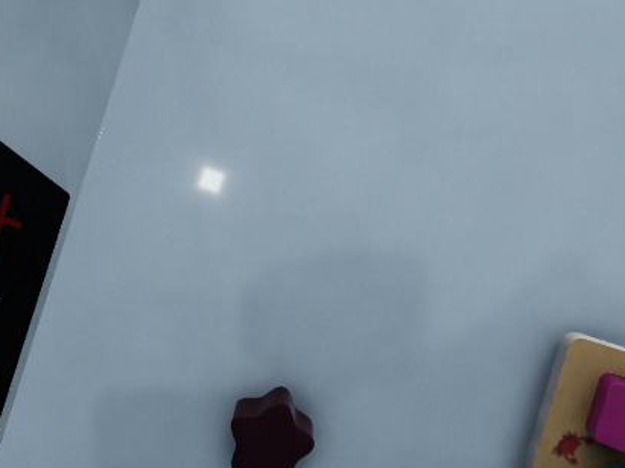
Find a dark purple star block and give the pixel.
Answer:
[262,439]

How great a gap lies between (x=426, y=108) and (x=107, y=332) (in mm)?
154

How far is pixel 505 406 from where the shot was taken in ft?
0.530

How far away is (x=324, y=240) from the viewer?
14.6 cm

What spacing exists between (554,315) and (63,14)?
26.3cm

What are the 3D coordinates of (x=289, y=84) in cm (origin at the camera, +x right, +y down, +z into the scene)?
(-1.0, -6.0, 13.6)

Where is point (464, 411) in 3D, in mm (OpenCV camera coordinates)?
(60, 70, 161)

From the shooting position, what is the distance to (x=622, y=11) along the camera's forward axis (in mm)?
141

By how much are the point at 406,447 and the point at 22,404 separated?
15.8cm

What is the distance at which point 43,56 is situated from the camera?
167mm

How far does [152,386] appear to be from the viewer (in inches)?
5.90

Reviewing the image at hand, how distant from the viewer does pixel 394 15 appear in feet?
0.443

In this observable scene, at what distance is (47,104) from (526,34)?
0.719 ft

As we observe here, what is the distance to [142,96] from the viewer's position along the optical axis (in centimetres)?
13.3

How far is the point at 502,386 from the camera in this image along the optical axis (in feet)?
0.526
